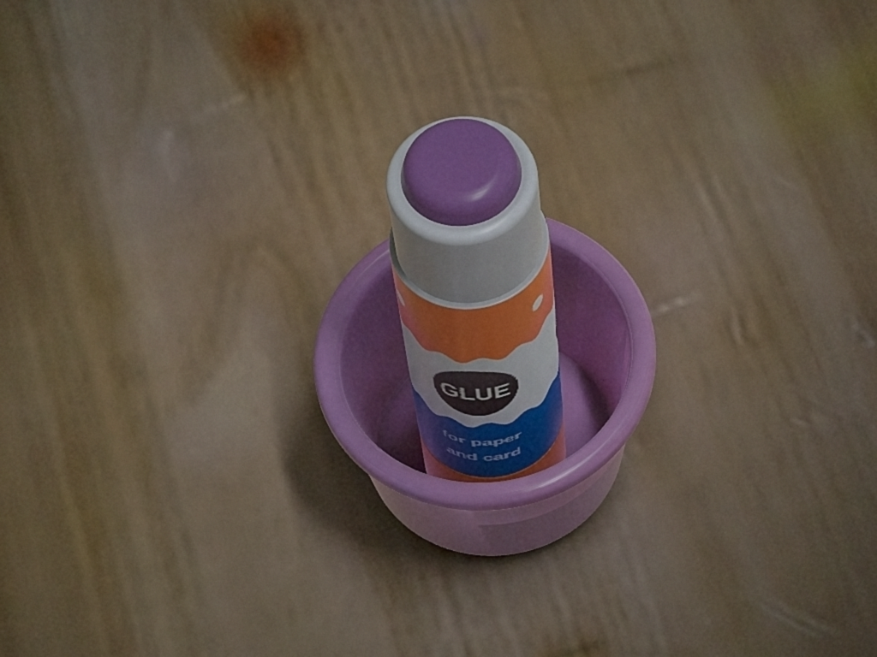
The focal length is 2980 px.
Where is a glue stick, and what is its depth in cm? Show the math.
Pixel: (442, 242)
Endpoints: (399, 309), (553, 289)
Span in the image = sqrt((553 - 399)^2 + (309 - 289)^2) = 155 px
Physical span ≈ 2.7 cm
Distance from the camera = focal length * physical span / span in the image = 2980 * 2.7 / 155 = 51.9 cm
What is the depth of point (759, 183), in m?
0.607
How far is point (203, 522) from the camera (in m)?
0.577
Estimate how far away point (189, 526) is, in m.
0.576
